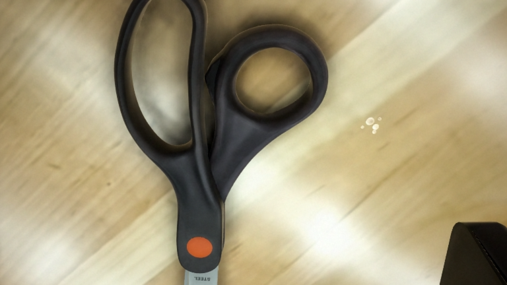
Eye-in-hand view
The left/right displacement of the scissors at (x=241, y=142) relative to the tool tip is 0.7 cm right.
The scissors have a depth from the camera of 16.2 cm.
The point at (x=263, y=183) lies at roughly 18.2 cm from the camera.
Right now, the point at (x=352, y=227) is 12.1 cm from the gripper tips.
In tool coordinates, the vertical delta from the gripper's pointing axis to the point at (x=249, y=10) is 2.5 cm up.
